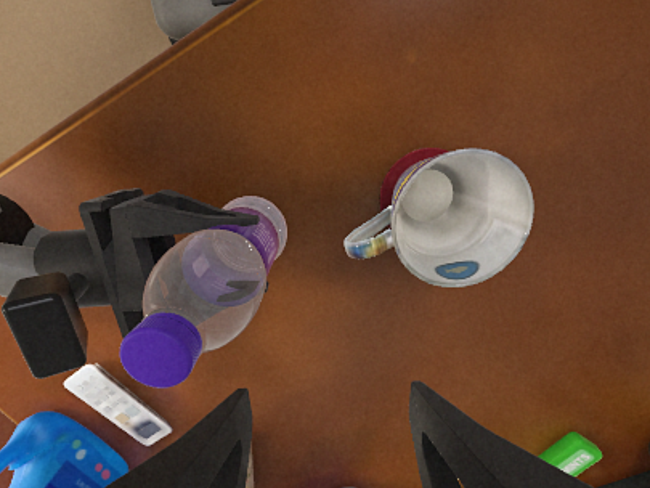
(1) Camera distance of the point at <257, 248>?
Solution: It's about 24.7 centimeters away.
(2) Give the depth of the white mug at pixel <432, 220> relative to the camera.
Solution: Maybe 34.9 centimeters.
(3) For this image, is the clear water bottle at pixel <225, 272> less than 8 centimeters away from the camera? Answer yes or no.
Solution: No.
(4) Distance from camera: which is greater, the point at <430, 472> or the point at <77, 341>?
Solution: The point at <77, 341> is the more distant one.
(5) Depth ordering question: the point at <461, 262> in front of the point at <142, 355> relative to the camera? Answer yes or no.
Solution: No.
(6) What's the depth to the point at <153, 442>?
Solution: 43.4 centimeters.
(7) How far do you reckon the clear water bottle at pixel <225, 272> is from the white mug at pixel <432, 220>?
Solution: Close to 22.4 centimeters.
